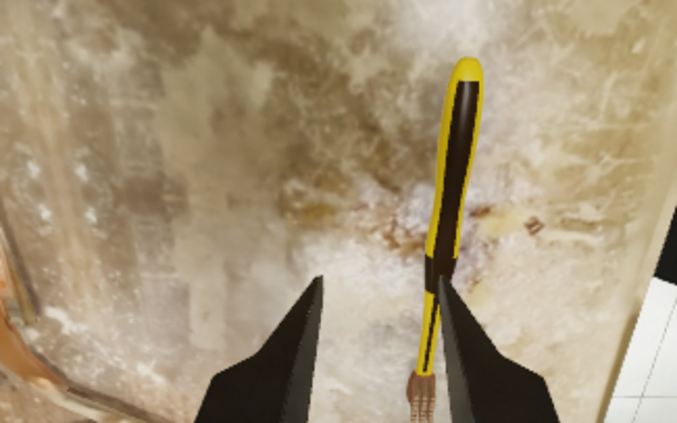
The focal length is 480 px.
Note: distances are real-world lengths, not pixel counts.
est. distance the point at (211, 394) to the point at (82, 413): 169 mm.
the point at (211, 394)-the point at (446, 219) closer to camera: The point at (211, 394).
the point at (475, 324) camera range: 86 mm.
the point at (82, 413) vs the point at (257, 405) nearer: The point at (257, 405).
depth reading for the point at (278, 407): 72 mm.
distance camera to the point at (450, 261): 156 mm.
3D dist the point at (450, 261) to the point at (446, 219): 16 mm.
